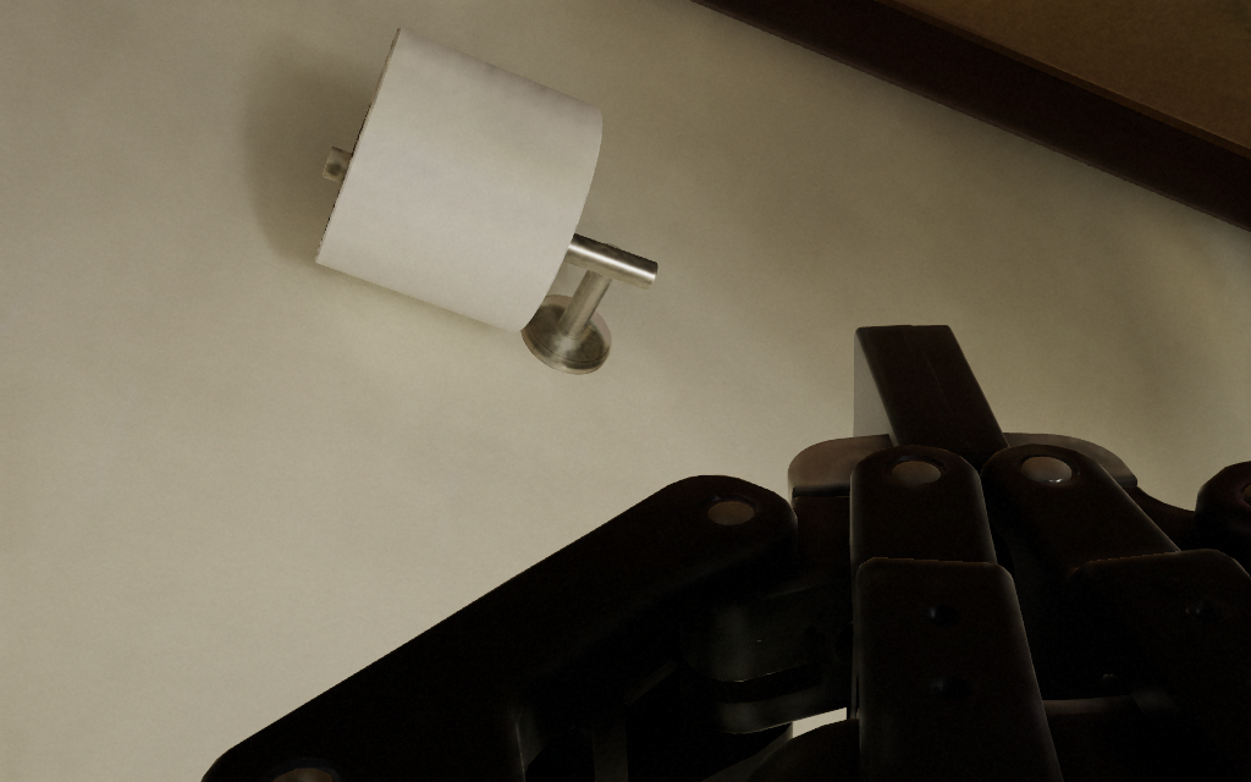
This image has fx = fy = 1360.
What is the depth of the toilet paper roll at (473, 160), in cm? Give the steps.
Actual size ≈ 11.5 cm
Edges: (424, 301), (506, 70)
Size in pixels = √((506 - 424)² + (301 - 70)²) = 245 px
Depth = focal length · actual size / size in pixels = 1360 · 11.5 / 245 = 63.8 cm
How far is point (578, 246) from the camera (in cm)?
66.1
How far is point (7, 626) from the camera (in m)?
0.51
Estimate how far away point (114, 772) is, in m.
0.49
